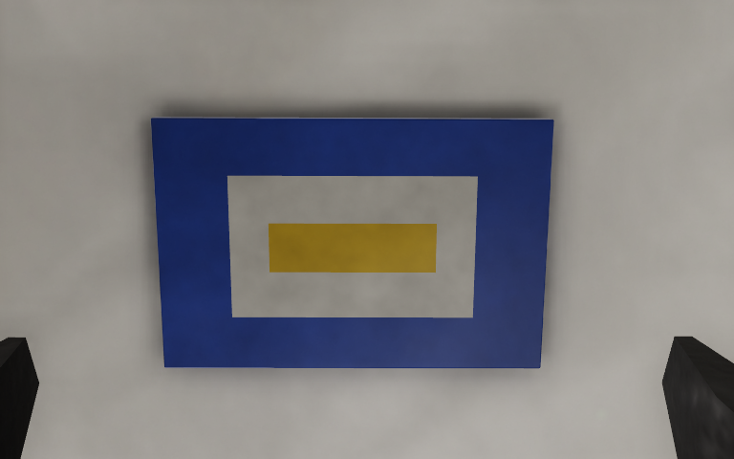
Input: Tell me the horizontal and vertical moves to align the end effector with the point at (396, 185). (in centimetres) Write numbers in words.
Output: one centimetre to the right, one centimetre up
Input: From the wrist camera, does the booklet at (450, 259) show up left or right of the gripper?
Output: right
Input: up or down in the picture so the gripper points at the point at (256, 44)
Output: up
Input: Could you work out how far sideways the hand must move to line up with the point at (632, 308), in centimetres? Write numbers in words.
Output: five centimetres to the right
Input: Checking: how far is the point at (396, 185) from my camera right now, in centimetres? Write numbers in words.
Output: thirteen centimetres
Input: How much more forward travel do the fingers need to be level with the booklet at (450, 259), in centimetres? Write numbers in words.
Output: three centimetres
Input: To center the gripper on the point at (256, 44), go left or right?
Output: left
